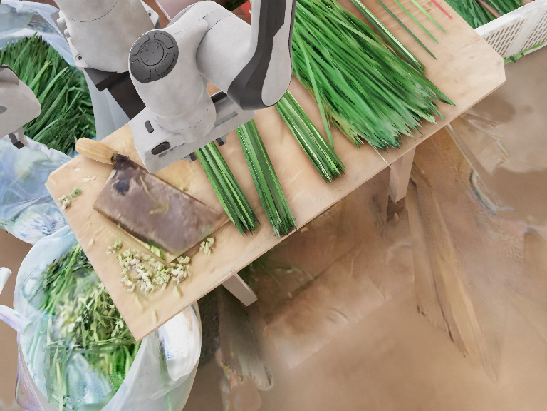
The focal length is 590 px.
The camera is separated from the cleaver knife at [175, 230] by one thousand twenty-eight millimetres.
Point [73, 347] and the cleaver knife at [175, 230] are three hundred ninety-four millimetres apart.
Comparing how far point [115, 38] and point [169, 349] are from the camera, the nearer is point [115, 38].
